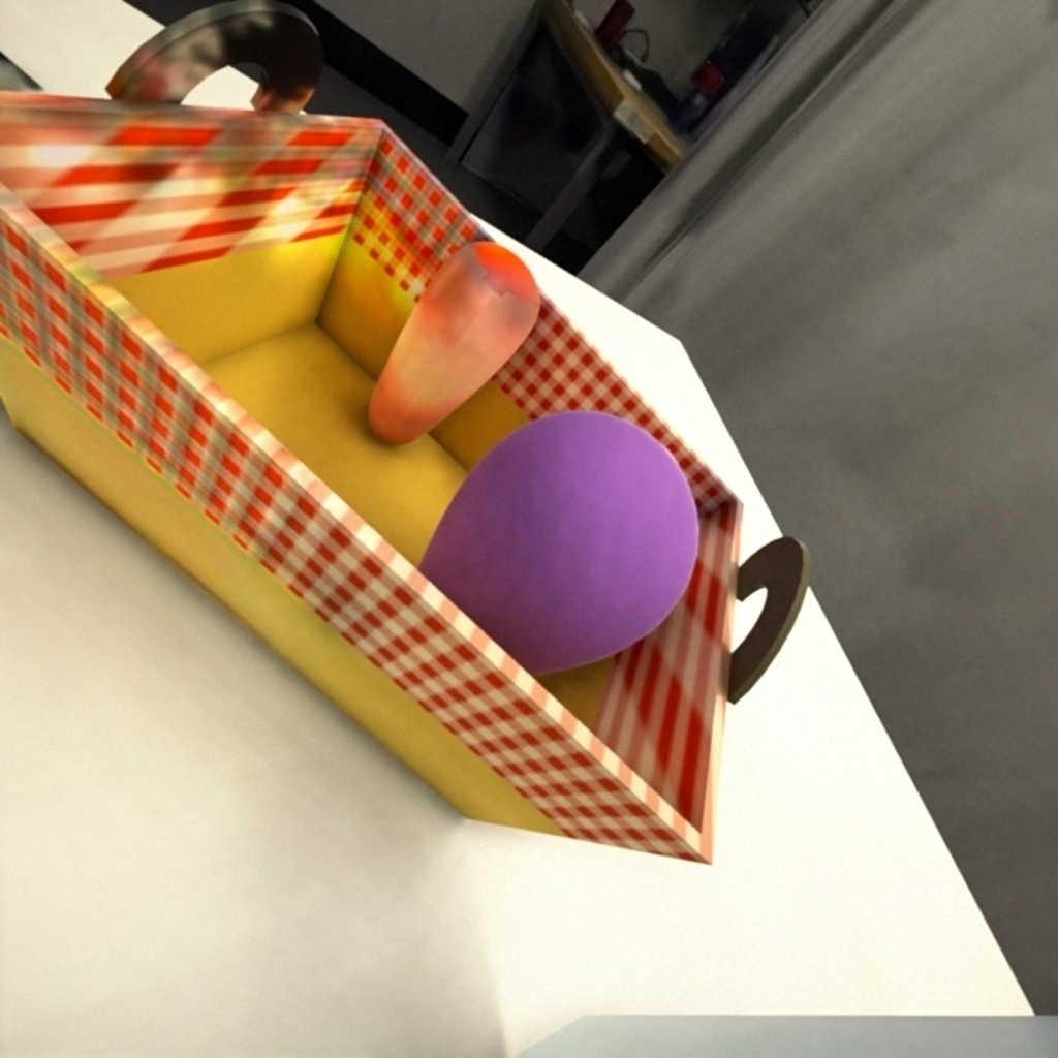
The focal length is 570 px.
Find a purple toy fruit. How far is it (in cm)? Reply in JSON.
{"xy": [555, 492], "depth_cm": 16.1}
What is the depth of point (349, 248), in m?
0.286
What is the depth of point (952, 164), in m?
0.970
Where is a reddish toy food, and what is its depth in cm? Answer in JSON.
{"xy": [494, 305], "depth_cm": 22.3}
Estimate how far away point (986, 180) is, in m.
0.927
